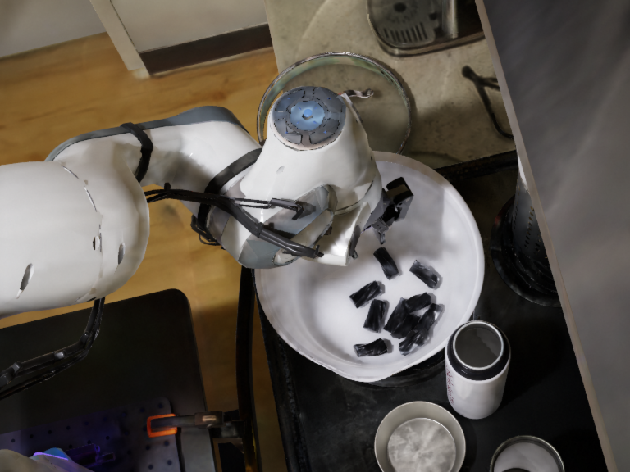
Give me the range from the camera to the white bottle at x=488, y=358. Measure in feet.

4.1 feet.

Is it more than 1.1 feet from the camera to the spot at pixel x=107, y=217? Reply YES or NO.

YES.

What's the camera's distance to the spot at pixel x=61, y=56 (feet)?

8.8 feet.

